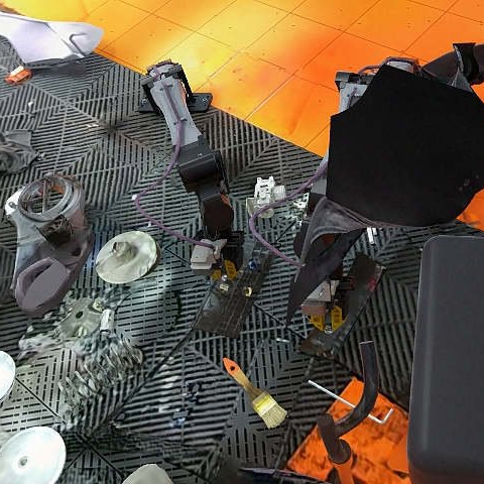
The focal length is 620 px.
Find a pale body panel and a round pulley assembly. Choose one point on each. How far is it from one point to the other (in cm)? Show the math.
Pale body panel: pixel (81, 40), depth ~ 182.7 cm
Round pulley assembly: pixel (136, 261), depth ~ 131.0 cm
Difference in the image plane ~ 70.3 cm
Depth difference = 182.7 - 131.0 = 51.7 cm
Straight-line distance = sqrt(difference in the image plane**2 + depth difference**2) = sqrt(70.3**2 + 51.7**2) = 87.3 cm
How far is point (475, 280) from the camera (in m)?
0.76
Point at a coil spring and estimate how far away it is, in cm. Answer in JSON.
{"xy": [70, 398], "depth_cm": 115.4}
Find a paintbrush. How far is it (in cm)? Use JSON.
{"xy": [270, 413], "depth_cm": 111.3}
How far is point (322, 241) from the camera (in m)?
1.04
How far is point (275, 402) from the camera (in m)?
1.13
